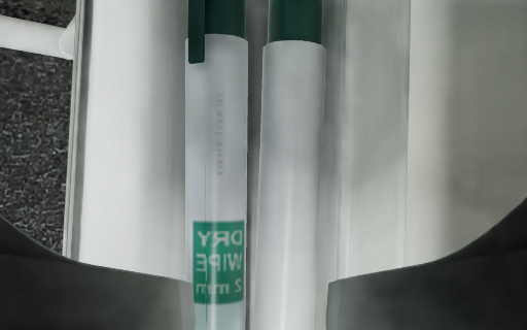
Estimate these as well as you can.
Can you tell me the distance from the gripper's fingers to the marker at (211, 208)? Roughly is fine.
=> That's about 4cm.
After going 20cm forward, am I still short of the spot at (408, 35)?
=> No.
If the end effector should aim straight at the spot at (265, 56), what in-plane move is needed? Roughly is fine.
=> Adjust 0cm right and 3cm up.
what's the in-plane offset to the spot at (408, 35) from the tool tip's line
Roughly is fine.
=> 5cm right and 4cm up to line up with the spot at (408, 35).
how far forward along the gripper's axis is the spot at (499, 88) relative to the finger tips
Roughly is fine.
=> 35cm or so.
Align with the spot at (499, 88): left or right?
=> Hmm, right.
